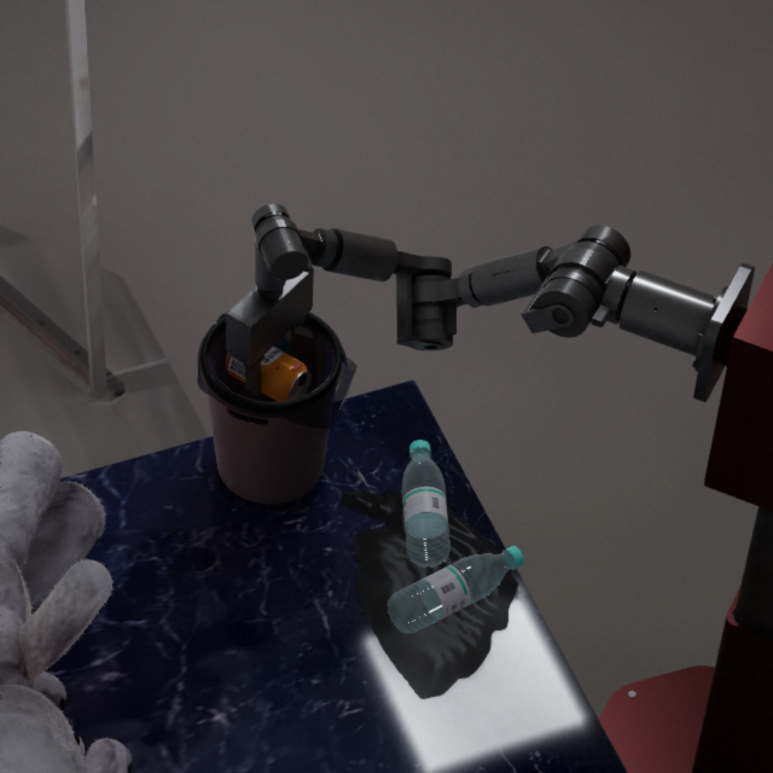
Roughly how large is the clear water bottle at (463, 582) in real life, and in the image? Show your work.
Physical size ≈ 20.0 cm
Edge pixels: (391, 619), (513, 557)
Apparent size = sqrt((513 - 391)^2 + (619 - 557)^2) = 137 px
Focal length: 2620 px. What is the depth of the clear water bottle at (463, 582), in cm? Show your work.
Depth = focal length * physical size / apparent size = 2620 * 20.0 / 137 = 382.5 cm
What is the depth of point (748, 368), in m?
3.266
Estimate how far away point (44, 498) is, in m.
3.686
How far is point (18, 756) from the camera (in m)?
3.348
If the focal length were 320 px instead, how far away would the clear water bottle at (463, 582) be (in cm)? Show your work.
Depth = focal length * physical size / apparent size = 320 * 20.0 / 137 = 46.7 cm
